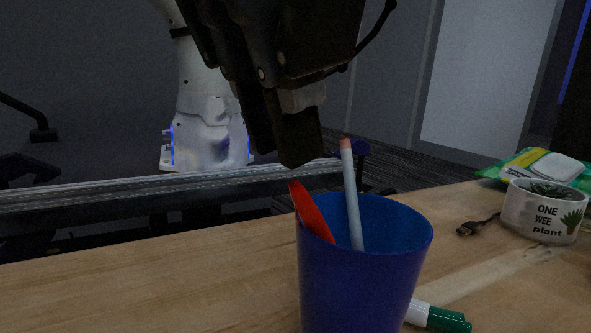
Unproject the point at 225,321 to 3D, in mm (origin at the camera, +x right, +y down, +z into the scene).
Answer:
(-51, 112, 249)

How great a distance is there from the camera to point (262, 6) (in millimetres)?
121

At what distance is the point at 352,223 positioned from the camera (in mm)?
230

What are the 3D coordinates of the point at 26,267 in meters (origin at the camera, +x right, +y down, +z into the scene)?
(-0.227, 0.085, 0.295)

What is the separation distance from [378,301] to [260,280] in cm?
14.0

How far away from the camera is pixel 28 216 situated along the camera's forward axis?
1.561 feet

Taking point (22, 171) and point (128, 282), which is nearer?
point (128, 282)

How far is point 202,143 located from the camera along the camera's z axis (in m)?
0.60

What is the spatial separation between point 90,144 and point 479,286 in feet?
2.71

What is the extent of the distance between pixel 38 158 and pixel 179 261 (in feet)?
1.83

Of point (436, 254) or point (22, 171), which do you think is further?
point (22, 171)

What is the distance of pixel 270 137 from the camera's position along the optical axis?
6.96 inches

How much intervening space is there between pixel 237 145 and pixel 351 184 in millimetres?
437

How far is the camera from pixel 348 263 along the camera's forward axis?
172mm

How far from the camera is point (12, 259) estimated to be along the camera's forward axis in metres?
0.52

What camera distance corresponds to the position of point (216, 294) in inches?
10.88
